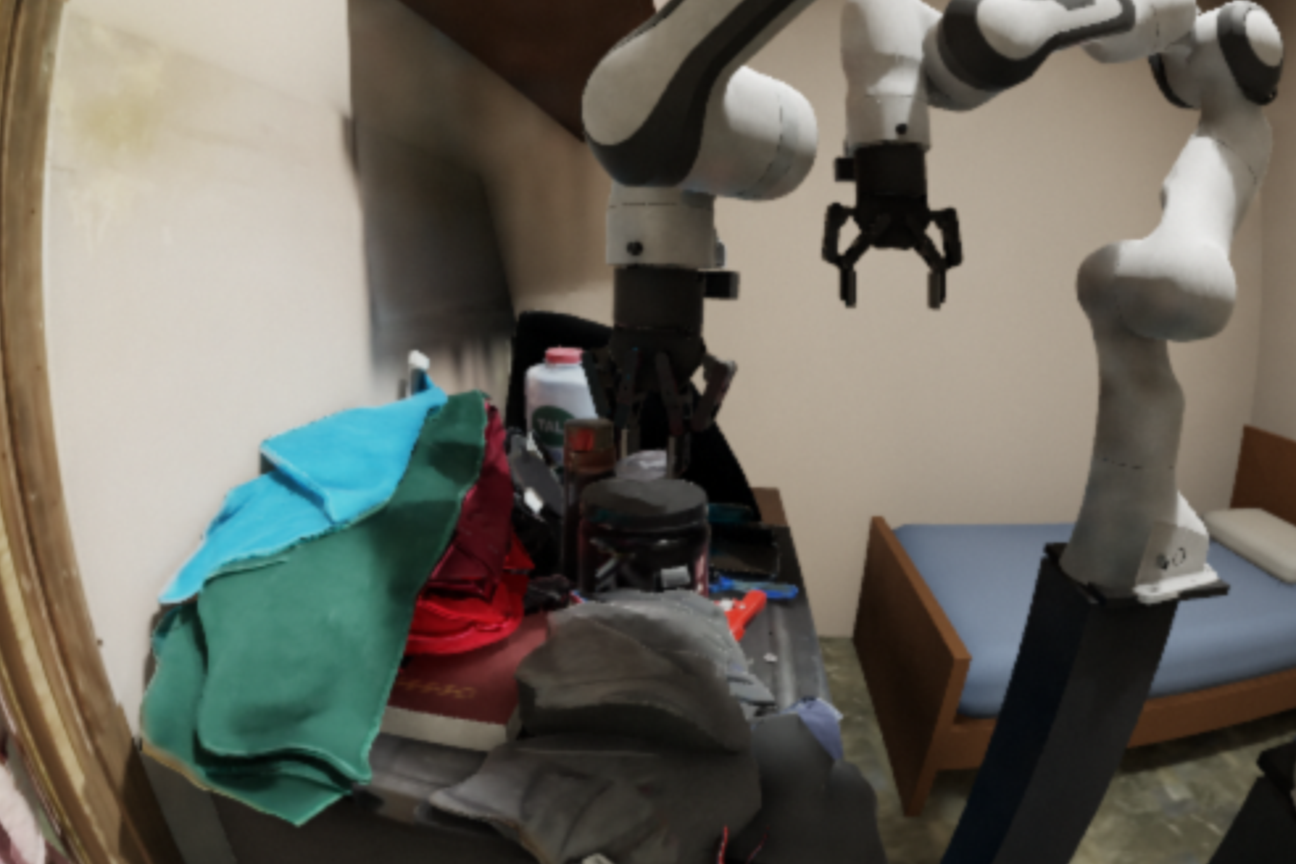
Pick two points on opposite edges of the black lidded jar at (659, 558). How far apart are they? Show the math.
Real size ≈ 11.6 cm
Edges: (579, 558), (708, 558)
Apparent size = 708 - 579 = 129 px
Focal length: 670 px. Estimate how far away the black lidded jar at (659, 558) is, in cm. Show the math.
Depth = focal length * real size / apparent size = 670 * 11.6 / 129 = 60.2 cm
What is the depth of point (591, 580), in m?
0.580
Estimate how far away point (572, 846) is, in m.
0.308
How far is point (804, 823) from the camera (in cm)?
31.0
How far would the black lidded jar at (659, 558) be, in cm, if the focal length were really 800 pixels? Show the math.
Depth = focal length * real size / apparent size = 800 * 11.6 / 129 = 71.9 cm
